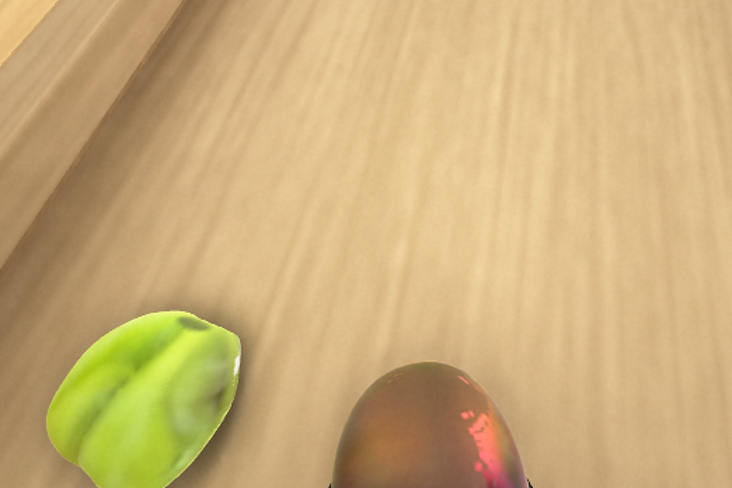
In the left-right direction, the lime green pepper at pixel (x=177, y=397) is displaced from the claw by 3 inches left.
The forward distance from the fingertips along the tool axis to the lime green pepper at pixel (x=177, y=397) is 1 inch.
